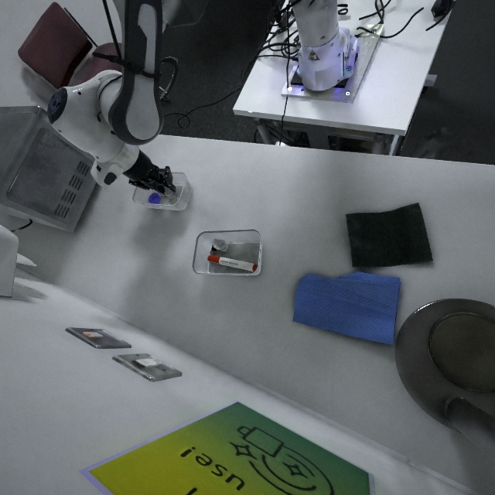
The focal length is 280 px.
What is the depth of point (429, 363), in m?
0.501
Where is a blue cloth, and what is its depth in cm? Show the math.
Position in the image: (326, 298)
Opposite edges: (342, 333), (351, 273)
Span in pixels = √((351 - 342)² + (333 - 273)²) = 61 px
Physical span ≈ 12.4 cm
Distance = focal length · physical span / span in pixels = 280 · 12.4 / 61 = 56.9 cm
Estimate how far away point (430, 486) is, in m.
0.404
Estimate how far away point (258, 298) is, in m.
0.650
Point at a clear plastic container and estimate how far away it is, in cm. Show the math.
Position in the image: (244, 247)
Opposite edges: (226, 275), (227, 229)
Span in pixels = √((227 - 226)² + (275 - 229)²) = 46 px
Physical span ≈ 11.3 cm
Distance = focal length · physical span / span in pixels = 280 · 11.3 / 46 = 68.8 cm
